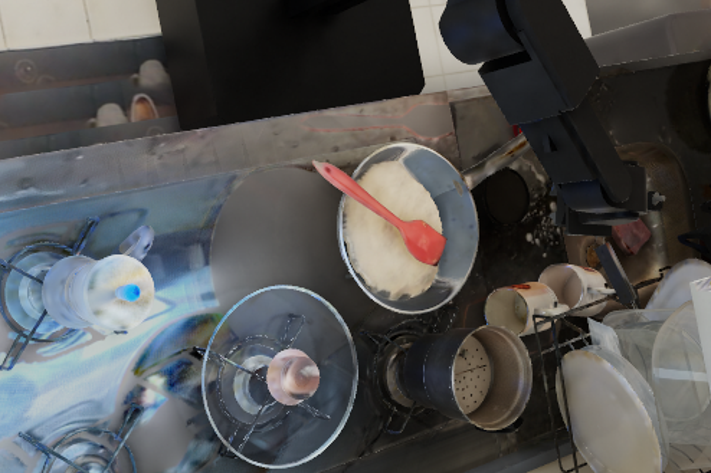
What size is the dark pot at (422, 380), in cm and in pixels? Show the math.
Actual size ≈ 18.3 cm
Edge pixels: (404, 379), (532, 379)
Size in the image = 532 - 404 = 128 px
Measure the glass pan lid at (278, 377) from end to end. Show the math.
Actual size ≈ 24.9 cm
Edge pixels: (218, 438), (341, 316)
Size in the image = sqrt((341 - 218)^2 + (438 - 316)^2) = 173 px
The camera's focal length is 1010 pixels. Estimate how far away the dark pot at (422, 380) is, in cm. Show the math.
Depth = focal length * actual size / size in the image = 1010 * 18.3 / 128 = 144.4 cm
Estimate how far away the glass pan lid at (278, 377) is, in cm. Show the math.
Depth = focal length * actual size / size in the image = 1010 * 24.9 / 173 = 145.4 cm
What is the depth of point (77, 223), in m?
1.34
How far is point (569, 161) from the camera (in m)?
1.22
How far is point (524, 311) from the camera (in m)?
1.71
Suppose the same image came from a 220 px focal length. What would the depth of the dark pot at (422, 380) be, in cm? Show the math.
Depth = focal length * actual size / size in the image = 220 * 18.3 / 128 = 31.5 cm
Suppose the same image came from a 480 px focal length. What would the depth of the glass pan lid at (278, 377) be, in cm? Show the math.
Depth = focal length * actual size / size in the image = 480 * 24.9 / 173 = 69.1 cm
